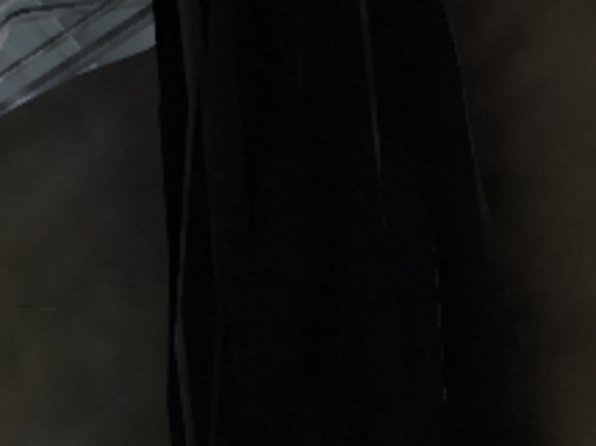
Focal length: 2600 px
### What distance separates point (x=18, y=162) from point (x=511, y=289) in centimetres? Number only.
16.2

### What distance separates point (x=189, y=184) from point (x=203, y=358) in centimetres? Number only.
4.4

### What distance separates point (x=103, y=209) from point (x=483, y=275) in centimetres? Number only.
13.5

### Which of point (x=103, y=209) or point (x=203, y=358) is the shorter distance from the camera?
point (x=203, y=358)

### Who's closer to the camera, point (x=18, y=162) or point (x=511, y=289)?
point (x=511, y=289)

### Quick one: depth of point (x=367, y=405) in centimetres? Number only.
42.7

